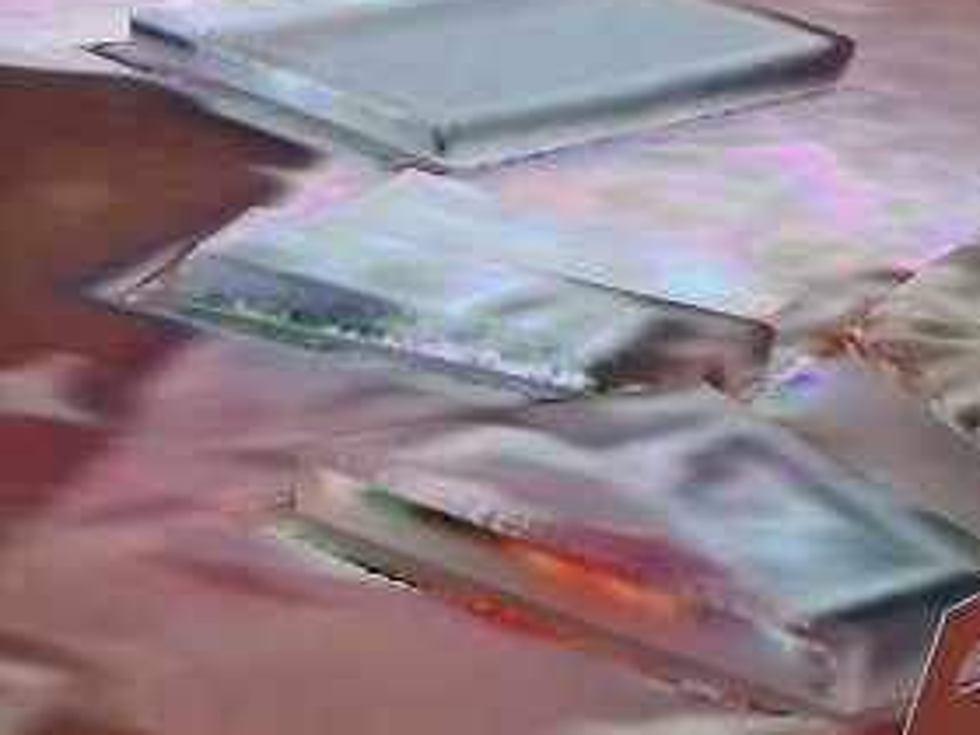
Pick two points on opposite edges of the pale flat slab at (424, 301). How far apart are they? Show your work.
True span ~ 11.3 cm
Opposite edges: (192, 249), (751, 374)
Apparent span = sqrt((751 - 192)**2 + (374 - 249)**2) = 573 px
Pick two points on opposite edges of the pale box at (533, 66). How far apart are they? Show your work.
True span ~ 14.3 cm
Opposite edges: (242, 89), (853, 41)
Apparent span = sqrt((853 - 242)**2 + (89 - 41)**2) = 613 px
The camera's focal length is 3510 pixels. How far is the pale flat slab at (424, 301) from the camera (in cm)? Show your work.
Distance = focal length * true span / apparent span = 3510 * 11.3 / 573 = 69.2 cm
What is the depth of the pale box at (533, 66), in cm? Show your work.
Distance = focal length * true span / apparent span = 3510 * 14.3 / 613 = 81.9 cm
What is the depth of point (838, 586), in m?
0.54
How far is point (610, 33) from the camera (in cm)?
82.0
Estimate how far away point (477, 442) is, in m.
0.58
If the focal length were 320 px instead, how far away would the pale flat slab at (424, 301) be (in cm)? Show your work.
Distance = focal length * true span / apparent span = 320 * 11.3 / 573 = 6.3 cm
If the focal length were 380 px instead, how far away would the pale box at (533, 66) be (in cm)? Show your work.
Distance = focal length * true span / apparent span = 380 * 14.3 / 613 = 8.9 cm
